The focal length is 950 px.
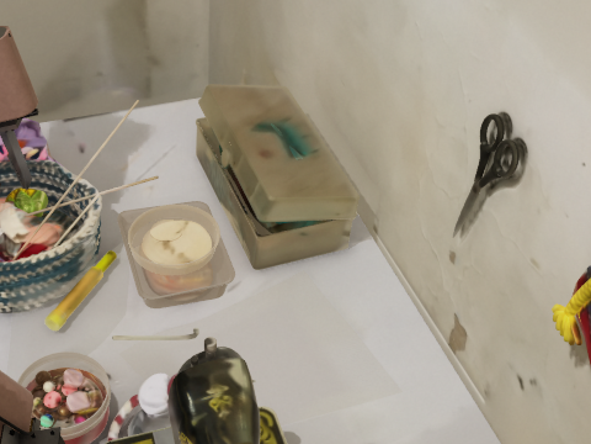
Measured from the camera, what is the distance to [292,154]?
49.93 inches

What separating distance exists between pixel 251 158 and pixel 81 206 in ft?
0.775

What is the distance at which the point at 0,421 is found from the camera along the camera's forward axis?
0.754 m

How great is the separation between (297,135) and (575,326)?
55.8cm

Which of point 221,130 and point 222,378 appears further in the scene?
point 221,130

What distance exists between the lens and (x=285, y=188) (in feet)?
3.939

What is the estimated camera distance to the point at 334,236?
125.8 cm

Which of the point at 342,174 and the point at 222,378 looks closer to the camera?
the point at 222,378

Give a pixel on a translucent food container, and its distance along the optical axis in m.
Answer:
[184,289], 1.168 m

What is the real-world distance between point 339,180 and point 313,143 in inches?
3.25

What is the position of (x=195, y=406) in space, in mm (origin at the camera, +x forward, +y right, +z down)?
(762, -81, 148)

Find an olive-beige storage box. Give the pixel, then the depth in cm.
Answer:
[241,156], 124.4 cm

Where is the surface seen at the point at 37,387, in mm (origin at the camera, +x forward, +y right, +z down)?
(1044, -286, 184)

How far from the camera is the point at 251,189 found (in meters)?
1.211

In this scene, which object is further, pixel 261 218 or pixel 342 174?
pixel 342 174

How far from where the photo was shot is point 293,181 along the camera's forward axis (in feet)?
3.993

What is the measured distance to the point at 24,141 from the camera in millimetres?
1318

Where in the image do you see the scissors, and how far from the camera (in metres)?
[501, 146], 0.942 metres

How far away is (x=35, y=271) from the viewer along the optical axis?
3.706 ft

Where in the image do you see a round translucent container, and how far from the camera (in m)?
[165,247], 1.212 m

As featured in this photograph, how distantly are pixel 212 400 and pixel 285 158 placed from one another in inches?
21.47
